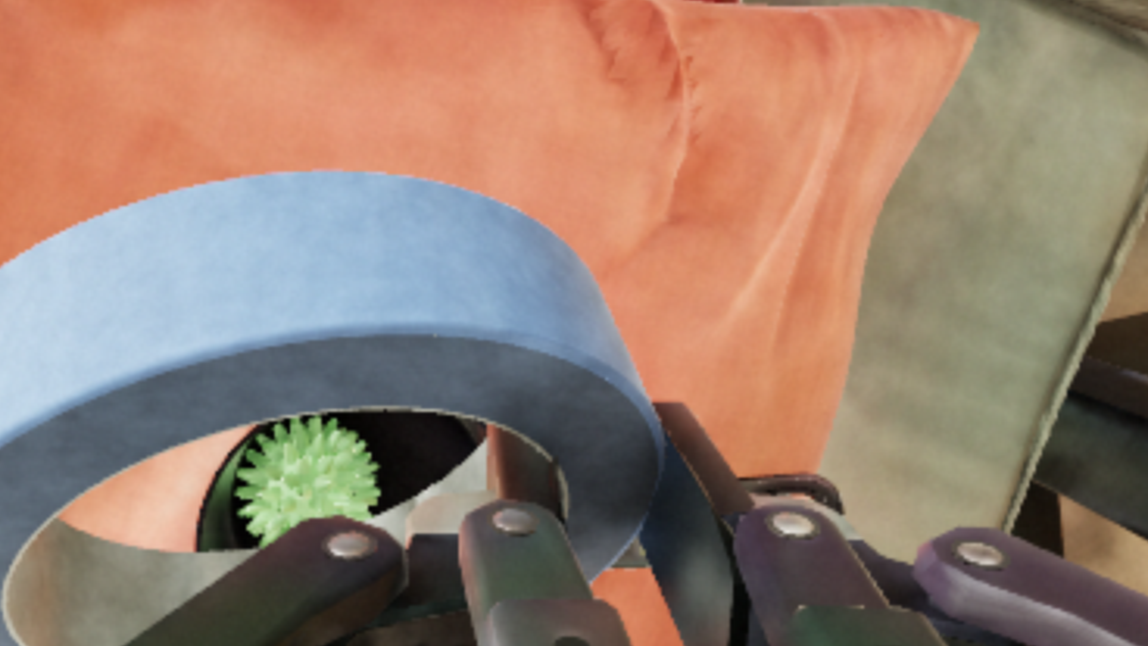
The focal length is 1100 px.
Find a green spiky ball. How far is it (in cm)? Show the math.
Position in the image: (310, 457)
Edges: (237, 491), (371, 458)
Apparent size = √((371 − 237)² + (491 − 458)²) = 138 px
True size ≈ 3.6 cm
Distance from the camera = focal length × true size / apparent size = 1100 × 3.6 / 138 = 28.7 cm
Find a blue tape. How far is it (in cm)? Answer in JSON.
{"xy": [276, 260], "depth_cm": 11.9}
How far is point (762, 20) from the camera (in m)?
0.360
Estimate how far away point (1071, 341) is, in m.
0.533
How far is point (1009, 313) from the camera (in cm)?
52.0
